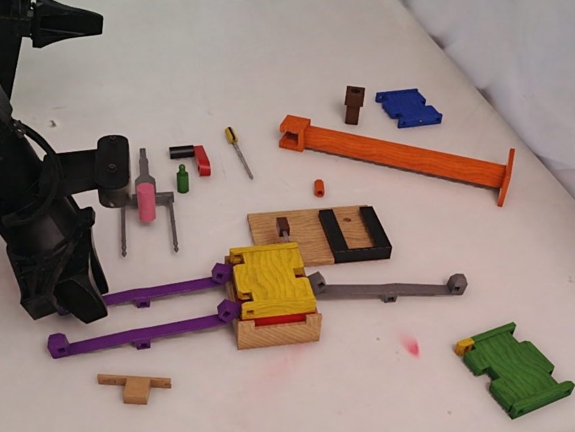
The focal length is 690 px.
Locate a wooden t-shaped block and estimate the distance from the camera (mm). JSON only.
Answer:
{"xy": [138, 385], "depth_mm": 586}

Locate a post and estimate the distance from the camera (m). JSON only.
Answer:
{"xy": [356, 144], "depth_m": 0.891}

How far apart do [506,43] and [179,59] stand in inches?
19.87

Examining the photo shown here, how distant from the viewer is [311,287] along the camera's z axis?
64.2cm

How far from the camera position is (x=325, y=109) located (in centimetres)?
101.9

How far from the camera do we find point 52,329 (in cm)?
64.6

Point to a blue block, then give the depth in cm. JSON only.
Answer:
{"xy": [398, 101], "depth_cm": 102.1}

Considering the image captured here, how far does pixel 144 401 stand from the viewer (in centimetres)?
58.1

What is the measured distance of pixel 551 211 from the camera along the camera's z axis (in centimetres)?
84.5

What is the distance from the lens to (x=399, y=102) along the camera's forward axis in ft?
3.338

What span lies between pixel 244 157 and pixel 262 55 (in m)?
0.315

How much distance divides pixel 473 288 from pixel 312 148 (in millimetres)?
309

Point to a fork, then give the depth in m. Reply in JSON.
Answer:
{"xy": [144, 190], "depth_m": 0.729}

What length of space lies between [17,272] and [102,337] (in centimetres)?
12.8

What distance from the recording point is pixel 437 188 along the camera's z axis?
2.855ft

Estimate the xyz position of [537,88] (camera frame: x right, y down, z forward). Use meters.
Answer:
(0.318, -0.162, 0.881)

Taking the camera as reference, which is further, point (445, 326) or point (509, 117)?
point (509, 117)

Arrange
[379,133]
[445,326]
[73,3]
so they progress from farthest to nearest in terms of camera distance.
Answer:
[73,3] → [379,133] → [445,326]

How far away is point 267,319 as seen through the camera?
628 mm

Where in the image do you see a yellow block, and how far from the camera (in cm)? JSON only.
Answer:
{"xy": [274, 287], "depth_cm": 63.8}

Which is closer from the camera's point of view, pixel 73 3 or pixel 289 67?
pixel 289 67

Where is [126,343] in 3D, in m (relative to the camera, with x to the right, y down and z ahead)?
(-0.150, 0.118, 0.638)

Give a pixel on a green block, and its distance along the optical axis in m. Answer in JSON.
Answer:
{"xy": [518, 391], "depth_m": 0.602}
